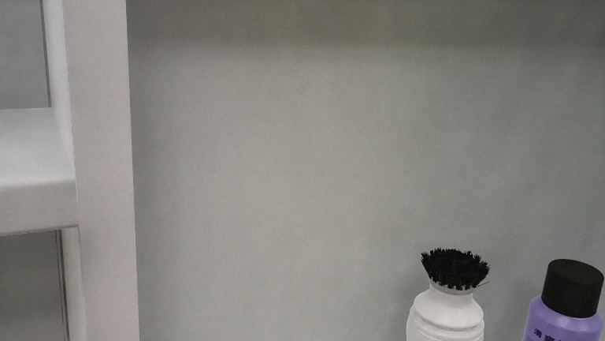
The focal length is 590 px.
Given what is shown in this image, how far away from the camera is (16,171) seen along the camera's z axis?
17.1 cm

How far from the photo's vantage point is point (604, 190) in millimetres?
429

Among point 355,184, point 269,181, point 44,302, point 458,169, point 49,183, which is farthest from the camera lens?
point 458,169

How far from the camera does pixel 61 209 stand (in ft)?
0.562

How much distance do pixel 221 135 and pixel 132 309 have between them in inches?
4.52

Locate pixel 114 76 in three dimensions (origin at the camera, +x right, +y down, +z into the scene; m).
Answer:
(-0.053, -0.026, 0.165)

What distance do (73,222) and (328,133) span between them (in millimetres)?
163

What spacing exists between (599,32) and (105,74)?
329 mm

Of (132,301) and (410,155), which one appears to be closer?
(132,301)

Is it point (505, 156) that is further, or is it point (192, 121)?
point (505, 156)

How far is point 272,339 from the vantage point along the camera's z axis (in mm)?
338

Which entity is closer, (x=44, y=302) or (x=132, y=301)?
(x=132, y=301)

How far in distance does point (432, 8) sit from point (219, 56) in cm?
12.1

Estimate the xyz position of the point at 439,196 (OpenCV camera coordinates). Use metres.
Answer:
(0.084, 0.016, 0.360)

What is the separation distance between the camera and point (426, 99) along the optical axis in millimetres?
333

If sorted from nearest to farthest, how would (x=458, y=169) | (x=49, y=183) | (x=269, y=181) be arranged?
(x=49, y=183) → (x=269, y=181) → (x=458, y=169)

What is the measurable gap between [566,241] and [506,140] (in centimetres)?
11.0

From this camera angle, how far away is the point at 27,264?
0.867ft

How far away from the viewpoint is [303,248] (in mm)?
327

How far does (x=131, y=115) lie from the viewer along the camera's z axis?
0.866ft

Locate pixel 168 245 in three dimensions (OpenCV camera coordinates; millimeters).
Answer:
(-66, 37, 291)

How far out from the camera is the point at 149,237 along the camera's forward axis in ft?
0.937

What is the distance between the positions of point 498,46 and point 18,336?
0.295 metres
